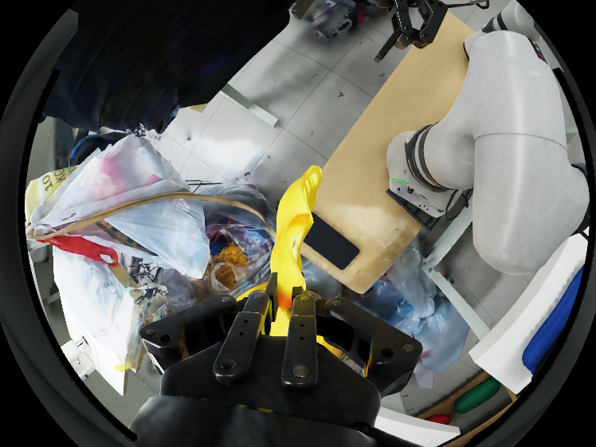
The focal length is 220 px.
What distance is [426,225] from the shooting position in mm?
488

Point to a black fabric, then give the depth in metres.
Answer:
[198,91], 0.256 metres

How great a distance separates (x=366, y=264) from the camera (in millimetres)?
560

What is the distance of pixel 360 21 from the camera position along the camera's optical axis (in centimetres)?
73.5

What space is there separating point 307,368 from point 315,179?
194 millimetres

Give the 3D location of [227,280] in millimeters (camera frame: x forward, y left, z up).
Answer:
(674, 235, -191)

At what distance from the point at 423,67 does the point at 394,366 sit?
673mm

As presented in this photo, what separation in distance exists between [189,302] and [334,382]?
2.951ft

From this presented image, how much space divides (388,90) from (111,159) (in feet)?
2.360

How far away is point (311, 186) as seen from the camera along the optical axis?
0.218 meters

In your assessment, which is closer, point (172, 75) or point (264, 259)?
point (172, 75)

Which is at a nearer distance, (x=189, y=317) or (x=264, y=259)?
(x=189, y=317)

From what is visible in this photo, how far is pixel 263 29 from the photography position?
214mm

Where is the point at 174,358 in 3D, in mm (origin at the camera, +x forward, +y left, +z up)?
(71, 54, -59)

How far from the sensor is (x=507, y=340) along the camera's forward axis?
0.283 meters

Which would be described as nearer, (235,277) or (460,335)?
(235,277)

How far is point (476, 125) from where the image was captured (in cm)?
14.2

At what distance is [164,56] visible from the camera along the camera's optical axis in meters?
0.166
